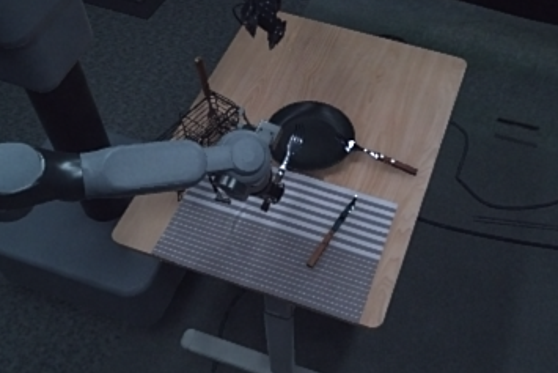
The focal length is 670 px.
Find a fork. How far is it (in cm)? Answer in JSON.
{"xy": [404, 166], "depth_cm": 152.1}
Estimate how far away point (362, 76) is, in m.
1.701
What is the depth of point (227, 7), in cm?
273.4
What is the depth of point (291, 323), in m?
1.534
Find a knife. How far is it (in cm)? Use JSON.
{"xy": [321, 249], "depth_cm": 139.7}
